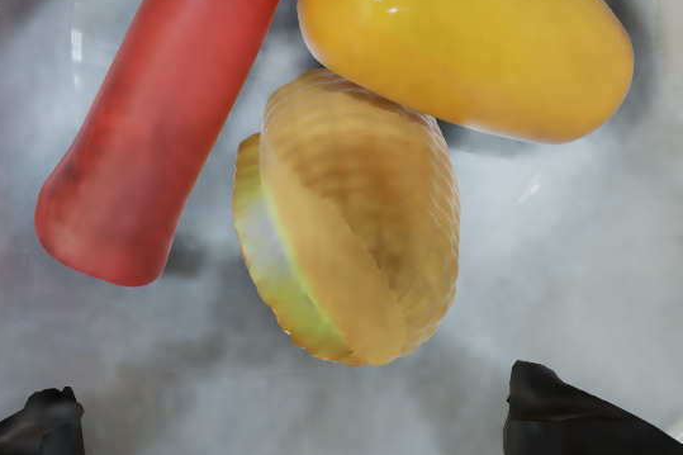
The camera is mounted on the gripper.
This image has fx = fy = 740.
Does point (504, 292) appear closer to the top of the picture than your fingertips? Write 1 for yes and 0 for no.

1

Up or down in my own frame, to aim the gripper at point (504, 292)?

Down

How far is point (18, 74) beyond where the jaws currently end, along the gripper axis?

5.1 centimetres

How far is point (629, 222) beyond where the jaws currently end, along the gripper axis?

3.2 centimetres

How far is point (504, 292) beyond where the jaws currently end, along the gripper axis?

4.3 centimetres

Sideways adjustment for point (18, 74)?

Left: 4.7 centimetres

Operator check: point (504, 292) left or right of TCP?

Right

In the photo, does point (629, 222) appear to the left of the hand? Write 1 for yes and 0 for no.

0

